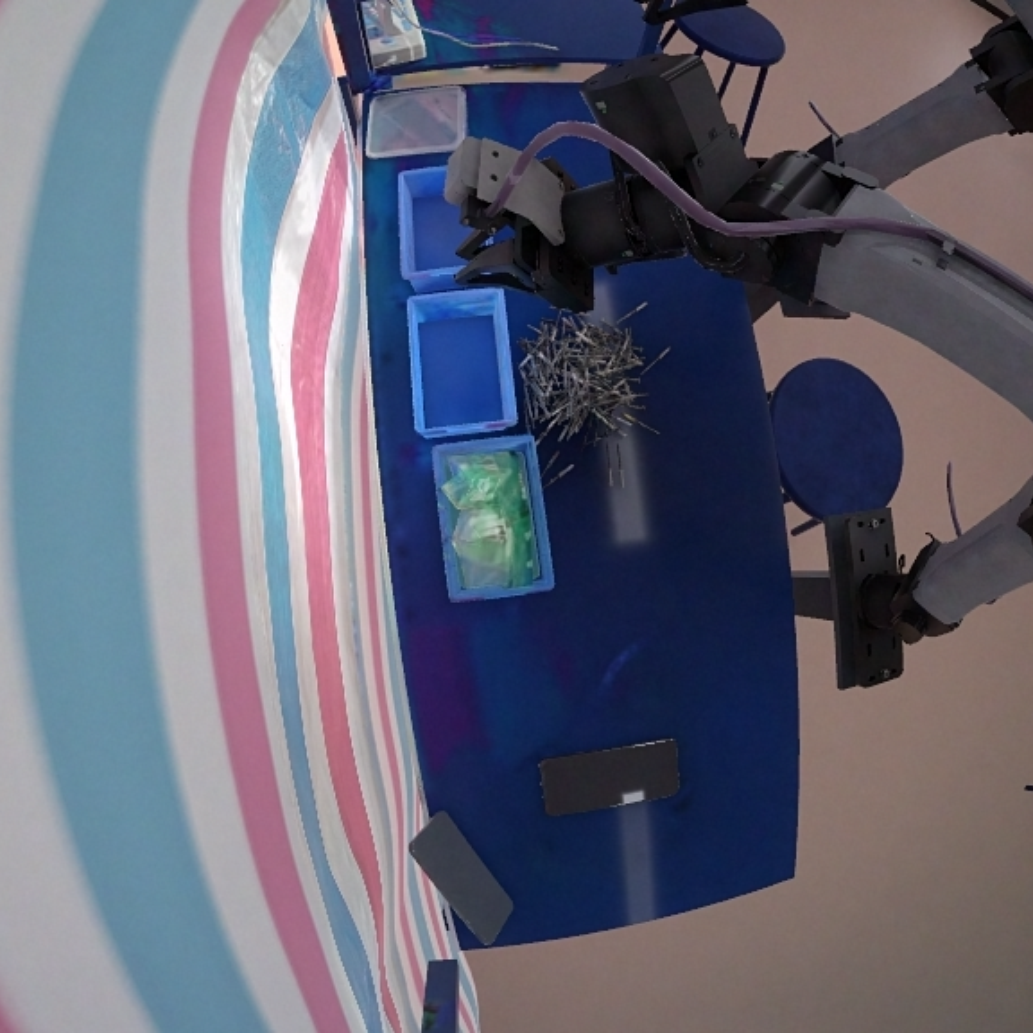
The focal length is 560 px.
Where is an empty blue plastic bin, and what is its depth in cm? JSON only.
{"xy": [468, 348], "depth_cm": 57.7}
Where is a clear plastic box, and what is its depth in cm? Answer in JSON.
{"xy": [442, 119], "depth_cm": 60.3}
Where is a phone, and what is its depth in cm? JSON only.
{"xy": [560, 777], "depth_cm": 54.5}
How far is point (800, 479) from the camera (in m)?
0.901
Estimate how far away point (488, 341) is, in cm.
57.9
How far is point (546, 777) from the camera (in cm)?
54.4
